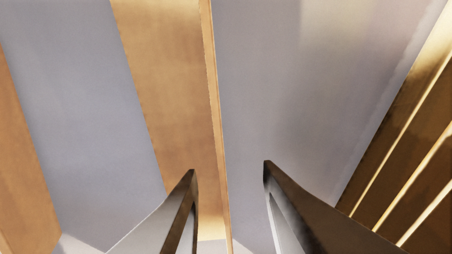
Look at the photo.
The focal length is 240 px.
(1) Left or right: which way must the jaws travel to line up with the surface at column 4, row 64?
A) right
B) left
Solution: B
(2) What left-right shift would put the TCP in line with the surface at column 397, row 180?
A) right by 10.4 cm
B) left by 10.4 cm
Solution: A
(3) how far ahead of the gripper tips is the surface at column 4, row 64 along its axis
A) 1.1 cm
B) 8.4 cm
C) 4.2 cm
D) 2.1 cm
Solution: C
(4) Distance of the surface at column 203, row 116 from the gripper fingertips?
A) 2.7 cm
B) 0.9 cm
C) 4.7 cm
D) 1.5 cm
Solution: C
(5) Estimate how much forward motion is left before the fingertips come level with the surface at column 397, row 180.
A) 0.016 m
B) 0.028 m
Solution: A
